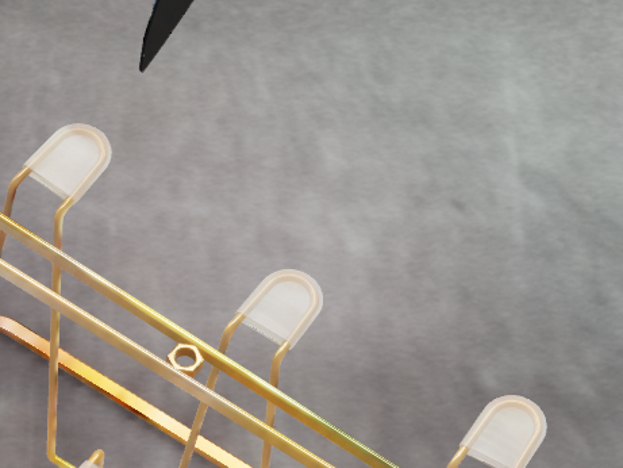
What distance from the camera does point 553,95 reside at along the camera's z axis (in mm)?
1908

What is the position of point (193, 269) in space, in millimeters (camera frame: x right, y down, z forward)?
(-39, 12, 1858)

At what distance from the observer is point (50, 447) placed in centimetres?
179.9

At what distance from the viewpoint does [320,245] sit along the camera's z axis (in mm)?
1867

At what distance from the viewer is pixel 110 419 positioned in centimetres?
182.4

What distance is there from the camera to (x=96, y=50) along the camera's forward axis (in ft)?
6.240

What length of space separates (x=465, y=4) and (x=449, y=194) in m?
0.079

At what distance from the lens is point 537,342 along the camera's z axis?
1854 millimetres

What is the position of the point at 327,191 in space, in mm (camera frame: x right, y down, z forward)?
(5, -14, 1879)

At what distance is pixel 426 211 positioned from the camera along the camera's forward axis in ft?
6.162

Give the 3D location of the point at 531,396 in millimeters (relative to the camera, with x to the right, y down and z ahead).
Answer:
(73, 54, 1842)

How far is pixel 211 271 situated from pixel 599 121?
0.149 meters

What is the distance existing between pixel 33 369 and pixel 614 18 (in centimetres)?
25.0

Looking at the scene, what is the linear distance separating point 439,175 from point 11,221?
267mm

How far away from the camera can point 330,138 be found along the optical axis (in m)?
1.891

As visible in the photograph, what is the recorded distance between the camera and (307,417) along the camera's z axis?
1630 millimetres
